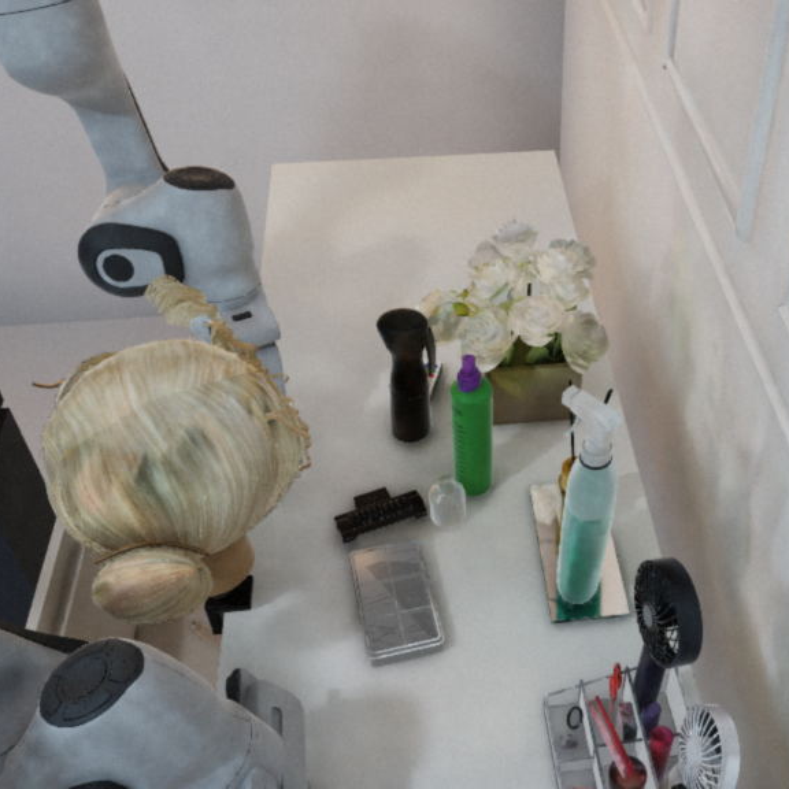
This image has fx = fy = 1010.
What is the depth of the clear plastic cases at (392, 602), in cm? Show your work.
Real size: about 7.8 cm
Opposite edges: (357, 610), (432, 594)
Apparent size = sqrt((432 - 357)^2 + (610 - 594)^2) = 77 px
Distance from the camera = focal length * real size / apparent size = 1010 * 7.8 / 77 = 102.3 cm
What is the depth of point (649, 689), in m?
0.936
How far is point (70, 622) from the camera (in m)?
1.134
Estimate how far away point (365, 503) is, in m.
1.144
